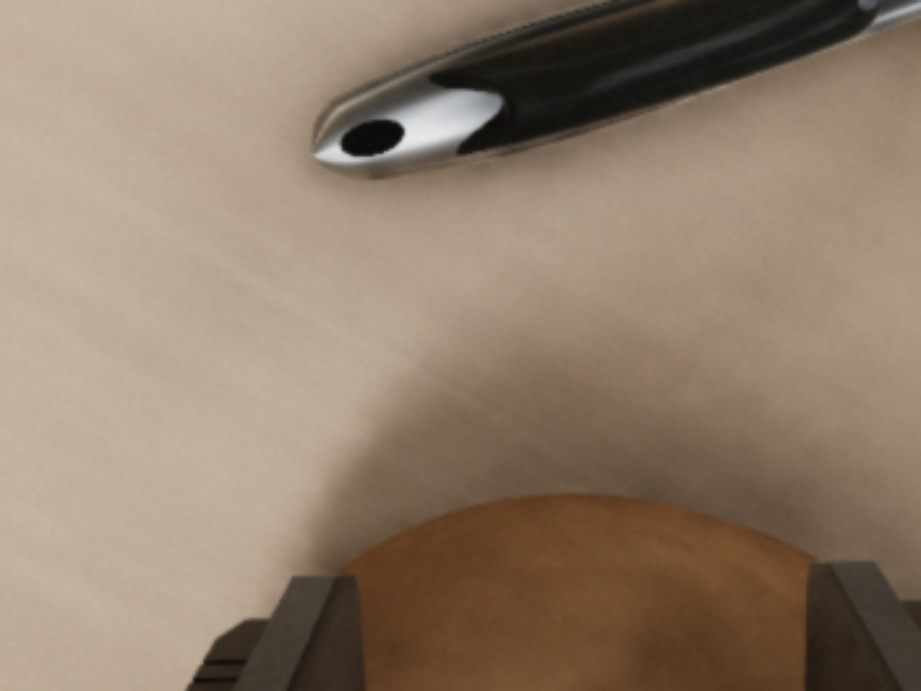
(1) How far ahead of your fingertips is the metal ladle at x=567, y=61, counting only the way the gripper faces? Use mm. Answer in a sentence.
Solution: The axial distance from the jaws to the metal ladle is 76 mm.
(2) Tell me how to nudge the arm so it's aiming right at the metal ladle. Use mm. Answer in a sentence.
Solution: To point right at the metal ladle, I need to shift 1 mm to the left and 65 mm up.
